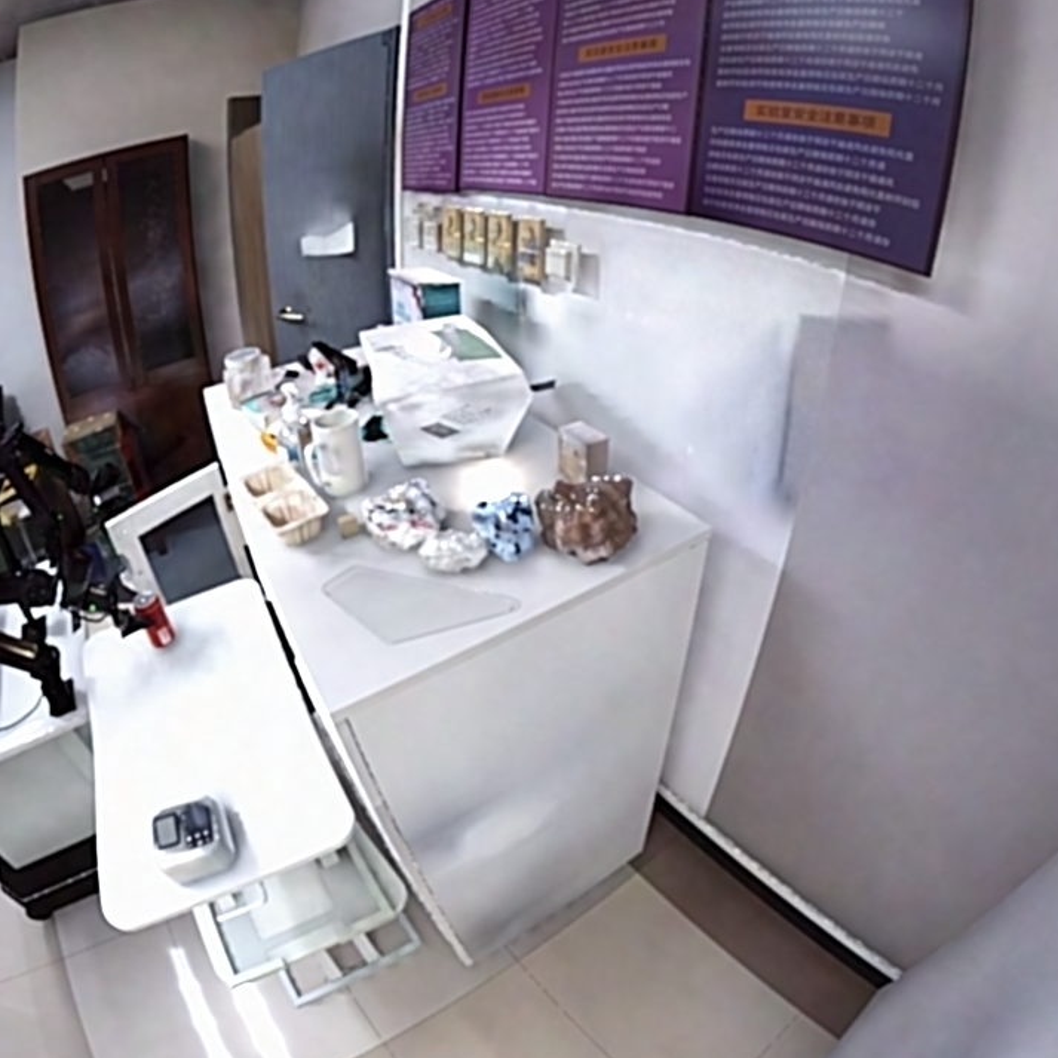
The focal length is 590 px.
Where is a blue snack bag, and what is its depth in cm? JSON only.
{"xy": [509, 529], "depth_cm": 76.1}
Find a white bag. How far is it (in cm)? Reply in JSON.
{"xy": [422, 401], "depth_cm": 88.9}
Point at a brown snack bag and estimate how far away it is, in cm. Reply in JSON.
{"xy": [564, 514], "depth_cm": 76.2}
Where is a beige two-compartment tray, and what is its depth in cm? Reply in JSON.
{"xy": [306, 509], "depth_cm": 83.3}
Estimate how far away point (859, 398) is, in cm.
79.6
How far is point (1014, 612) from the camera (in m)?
0.701
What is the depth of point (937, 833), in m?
0.893
